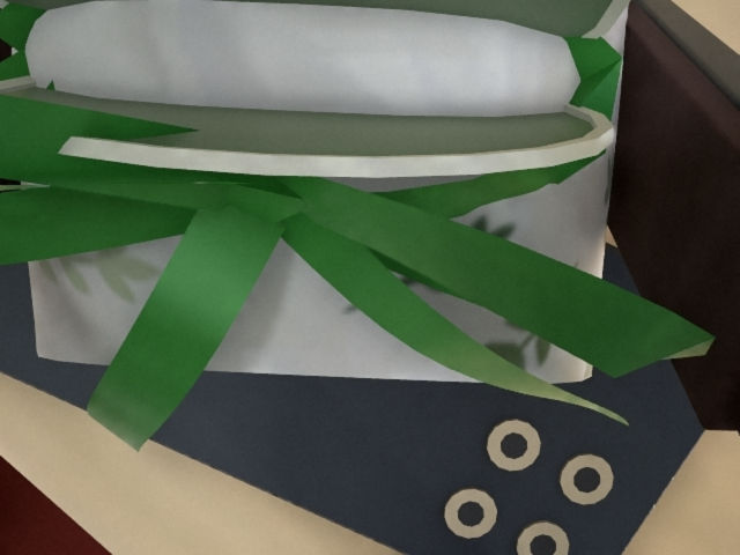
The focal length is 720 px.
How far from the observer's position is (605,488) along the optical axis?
168mm

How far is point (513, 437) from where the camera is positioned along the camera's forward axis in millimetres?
166

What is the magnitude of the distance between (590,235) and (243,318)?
0.109 ft

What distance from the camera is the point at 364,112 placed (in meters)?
0.052

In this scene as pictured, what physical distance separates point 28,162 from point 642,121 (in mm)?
55

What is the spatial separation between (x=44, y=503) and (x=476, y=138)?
80.8 cm

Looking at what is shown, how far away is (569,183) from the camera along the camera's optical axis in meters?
0.060

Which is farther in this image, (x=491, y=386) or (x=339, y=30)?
(x=491, y=386)

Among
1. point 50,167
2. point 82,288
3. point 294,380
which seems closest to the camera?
point 50,167

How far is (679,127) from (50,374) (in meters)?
0.148

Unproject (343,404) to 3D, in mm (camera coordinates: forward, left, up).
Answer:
(166, 6, -29)

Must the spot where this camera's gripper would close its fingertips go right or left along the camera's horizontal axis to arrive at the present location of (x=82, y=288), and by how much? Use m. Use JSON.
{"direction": "left", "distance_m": 0.020}

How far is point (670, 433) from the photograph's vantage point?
167 mm

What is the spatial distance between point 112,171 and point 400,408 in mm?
130

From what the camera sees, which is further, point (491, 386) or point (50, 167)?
point (491, 386)

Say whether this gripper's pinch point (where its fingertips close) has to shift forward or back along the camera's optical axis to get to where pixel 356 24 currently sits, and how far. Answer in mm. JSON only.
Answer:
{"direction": "back", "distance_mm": 43}

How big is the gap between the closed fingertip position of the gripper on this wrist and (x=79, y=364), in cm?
10.6

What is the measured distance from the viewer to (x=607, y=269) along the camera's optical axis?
162 mm

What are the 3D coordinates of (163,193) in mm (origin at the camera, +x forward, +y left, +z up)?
(48, 14, 6)

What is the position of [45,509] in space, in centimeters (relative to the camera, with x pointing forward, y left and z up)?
(74.0, 33.2, -23.7)

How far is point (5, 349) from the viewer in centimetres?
16.5

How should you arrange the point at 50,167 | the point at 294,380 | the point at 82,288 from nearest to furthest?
the point at 50,167 → the point at 82,288 → the point at 294,380

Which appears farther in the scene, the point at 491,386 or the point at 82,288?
the point at 491,386

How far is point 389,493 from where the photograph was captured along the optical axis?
170mm

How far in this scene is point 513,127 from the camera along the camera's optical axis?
0.164 ft

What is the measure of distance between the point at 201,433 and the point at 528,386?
12.2cm

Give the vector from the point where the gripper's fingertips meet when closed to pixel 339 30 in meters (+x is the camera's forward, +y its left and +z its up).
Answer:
(-0.043, -0.003, -0.011)
